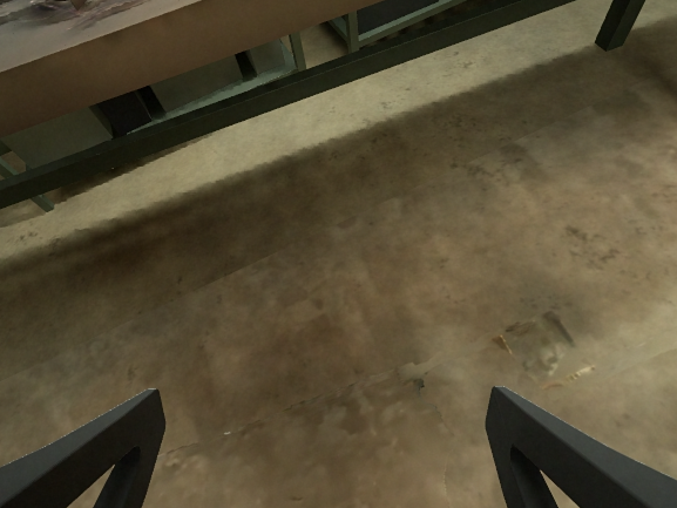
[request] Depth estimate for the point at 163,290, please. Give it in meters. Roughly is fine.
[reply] Approx. 1.1m
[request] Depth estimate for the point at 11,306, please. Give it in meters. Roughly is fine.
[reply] Approx. 1.2m
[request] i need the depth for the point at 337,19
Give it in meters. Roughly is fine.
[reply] Approx. 1.5m
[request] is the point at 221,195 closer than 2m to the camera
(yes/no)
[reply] Yes
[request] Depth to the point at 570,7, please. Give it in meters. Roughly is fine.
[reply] Approx. 1.5m
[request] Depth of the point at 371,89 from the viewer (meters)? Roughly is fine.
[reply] Approx. 1.5m
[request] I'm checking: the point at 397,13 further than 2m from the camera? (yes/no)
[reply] No
